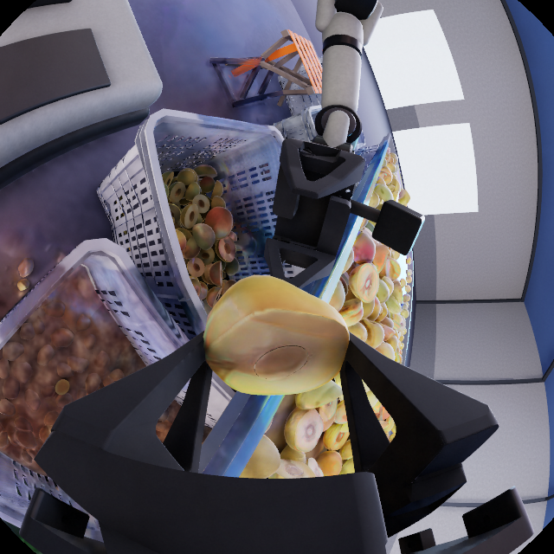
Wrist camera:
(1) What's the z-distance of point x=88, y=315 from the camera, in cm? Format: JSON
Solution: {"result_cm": 30.4}
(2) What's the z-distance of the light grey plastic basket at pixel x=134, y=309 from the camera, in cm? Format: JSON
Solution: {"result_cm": 28.5}
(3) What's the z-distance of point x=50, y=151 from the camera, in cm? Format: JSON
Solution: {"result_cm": 26.9}
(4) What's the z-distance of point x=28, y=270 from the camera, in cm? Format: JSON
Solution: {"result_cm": 30.5}
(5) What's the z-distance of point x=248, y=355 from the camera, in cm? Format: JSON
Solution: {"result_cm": 9.7}
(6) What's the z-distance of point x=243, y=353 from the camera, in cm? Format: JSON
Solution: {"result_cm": 9.6}
